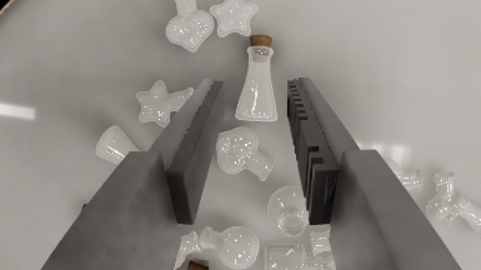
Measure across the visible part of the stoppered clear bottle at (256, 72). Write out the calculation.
Actual span ≈ 2.8 cm
Edges: (256, 46), (256, 121)
Span in pixels = 121 − 46 = 75 px
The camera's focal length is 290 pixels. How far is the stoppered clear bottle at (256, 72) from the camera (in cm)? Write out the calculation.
Distance = focal length × actual span ÷ span in pixels = 290 × 2.8 ÷ 75 = 10.8 cm
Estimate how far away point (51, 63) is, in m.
0.121
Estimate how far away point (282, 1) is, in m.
0.116
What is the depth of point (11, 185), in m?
0.126
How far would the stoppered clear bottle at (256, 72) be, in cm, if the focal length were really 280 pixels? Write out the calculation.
Distance = focal length × actual span ÷ span in pixels = 280 × 2.8 ÷ 75 = 10.5 cm
